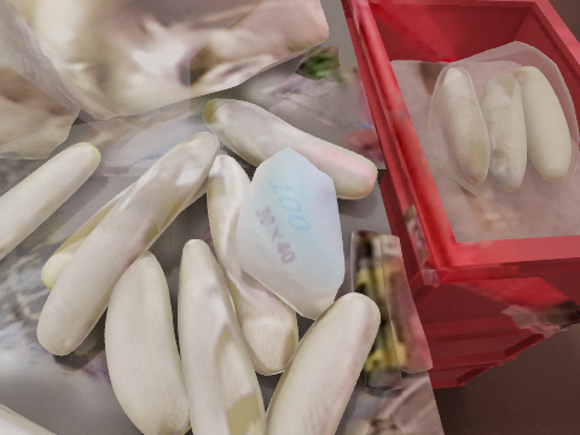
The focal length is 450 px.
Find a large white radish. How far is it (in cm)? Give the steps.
Pixel: (330, 371)
Edge pixels: (293, 355), (356, 382)
Size in the image = √((356 − 293)² + (382 − 355)²) = 69 px
Real size ≈ 6.7 cm
Depth = focal length × real size / size in the image = 450 × 6.7 / 69 = 43.7 cm
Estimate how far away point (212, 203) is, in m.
0.516
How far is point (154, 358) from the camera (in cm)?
42.0
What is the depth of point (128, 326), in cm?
42.8
